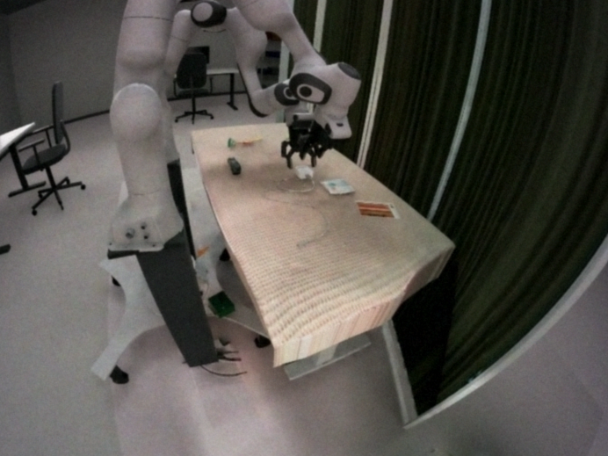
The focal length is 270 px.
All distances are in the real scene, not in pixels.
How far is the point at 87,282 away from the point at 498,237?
1.99 metres

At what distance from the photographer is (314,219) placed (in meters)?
0.79

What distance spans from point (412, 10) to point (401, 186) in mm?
722

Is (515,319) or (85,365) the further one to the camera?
(85,365)

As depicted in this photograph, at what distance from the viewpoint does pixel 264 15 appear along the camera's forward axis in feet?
1.50

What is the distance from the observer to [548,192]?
42.7cm

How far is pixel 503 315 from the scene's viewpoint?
543 mm

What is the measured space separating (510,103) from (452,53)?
0.999ft

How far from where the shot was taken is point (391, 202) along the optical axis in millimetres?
917

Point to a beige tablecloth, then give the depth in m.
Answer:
(336, 306), 0.579 m

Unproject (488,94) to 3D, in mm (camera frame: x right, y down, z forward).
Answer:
(535, -385, 601)

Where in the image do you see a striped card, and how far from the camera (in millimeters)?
[381,210], 864 millimeters

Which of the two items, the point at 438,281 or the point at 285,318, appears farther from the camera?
the point at 438,281

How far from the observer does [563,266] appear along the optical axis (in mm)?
380

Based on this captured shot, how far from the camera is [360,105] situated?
3.831 feet

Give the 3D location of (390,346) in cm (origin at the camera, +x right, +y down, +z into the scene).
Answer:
(43.0, 58.0, 121.5)

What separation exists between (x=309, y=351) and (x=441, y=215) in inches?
25.56

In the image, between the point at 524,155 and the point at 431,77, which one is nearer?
the point at 524,155

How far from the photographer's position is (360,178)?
3.400 ft
